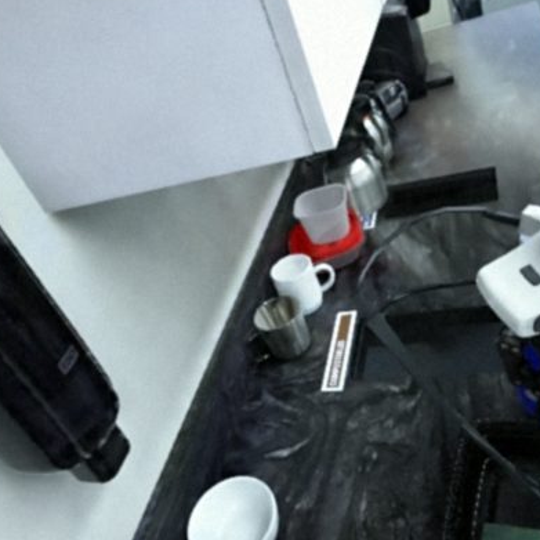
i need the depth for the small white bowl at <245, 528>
Approximately 0.754 meters.

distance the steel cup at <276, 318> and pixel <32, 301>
Straight line: 0.623 meters.

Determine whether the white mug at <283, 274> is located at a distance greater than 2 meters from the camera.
No.

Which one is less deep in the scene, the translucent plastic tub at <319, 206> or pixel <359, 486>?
Looks like pixel <359, 486>.

